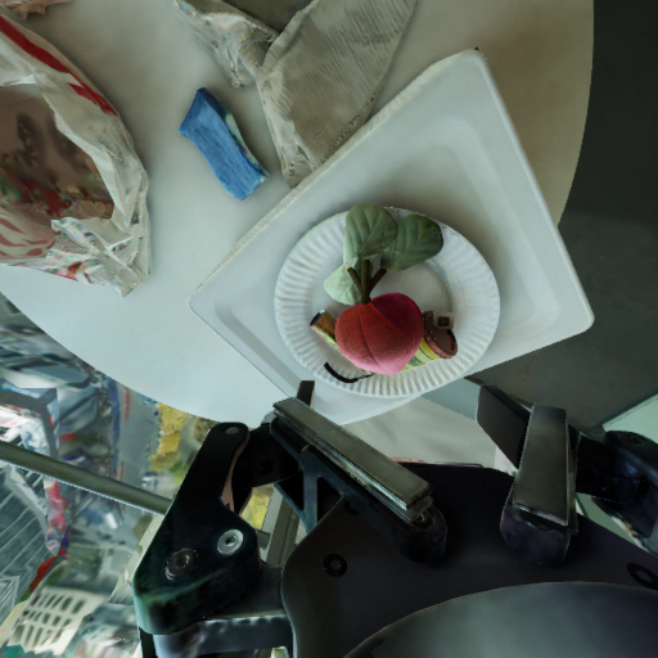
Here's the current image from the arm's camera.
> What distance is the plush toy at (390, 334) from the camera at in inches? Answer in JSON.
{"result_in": 9.1}
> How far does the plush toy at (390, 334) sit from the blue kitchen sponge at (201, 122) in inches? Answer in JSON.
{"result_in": 13.9}
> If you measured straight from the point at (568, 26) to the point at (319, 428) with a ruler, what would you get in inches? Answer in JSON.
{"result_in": 17.4}
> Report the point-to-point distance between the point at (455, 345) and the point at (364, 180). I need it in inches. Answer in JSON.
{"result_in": 6.9}
